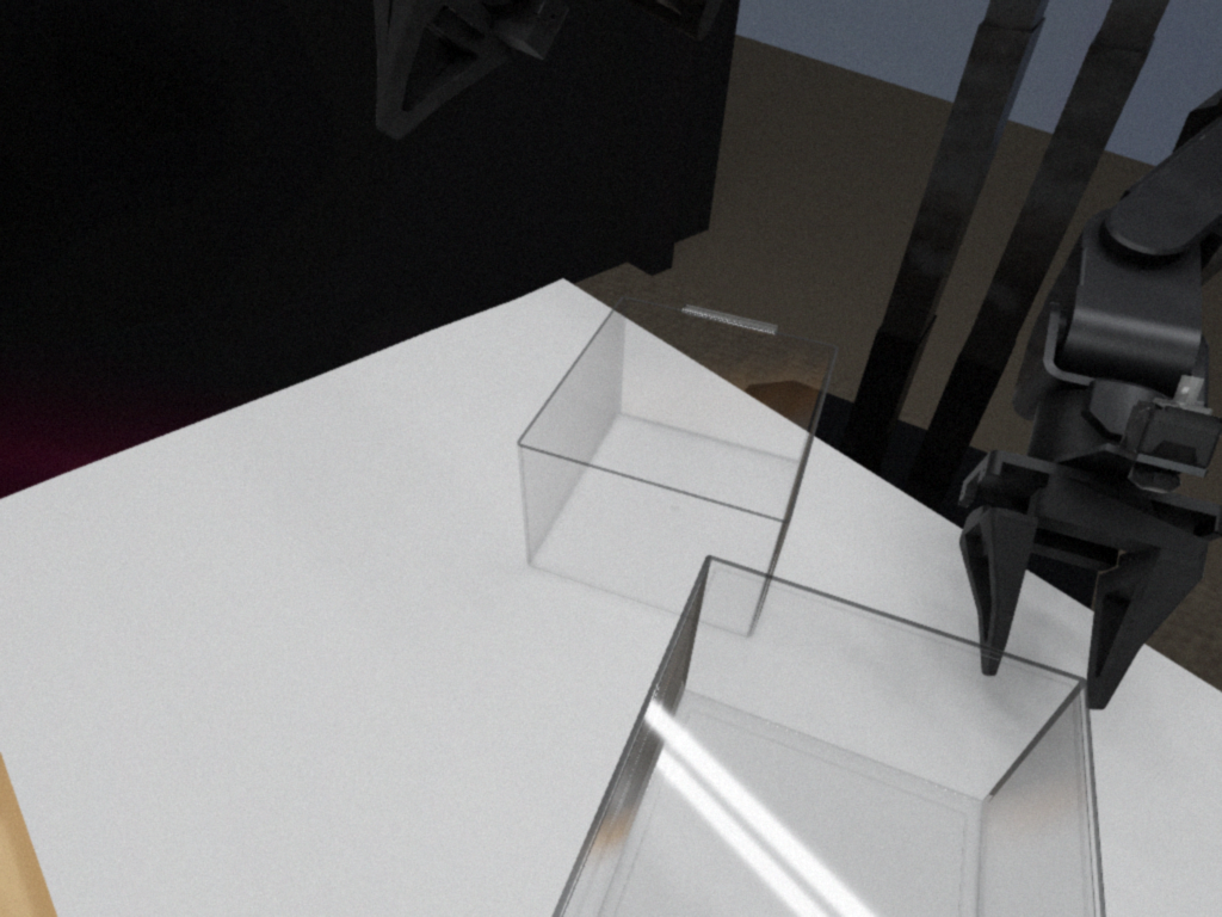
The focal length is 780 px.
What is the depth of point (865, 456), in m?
1.04
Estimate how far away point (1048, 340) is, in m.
0.40
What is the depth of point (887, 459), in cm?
129.2
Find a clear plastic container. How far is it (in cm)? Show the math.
Pixel: (702, 392)
Edges: (621, 596), (702, 308)
Span in pixels = sqrt((702 - 621)^2 + (596 - 308)^2) = 299 px
Real span: about 19.4 cm
Depth = focal length * real span / span in pixels = 780 * 19.4 / 299 = 50.6 cm
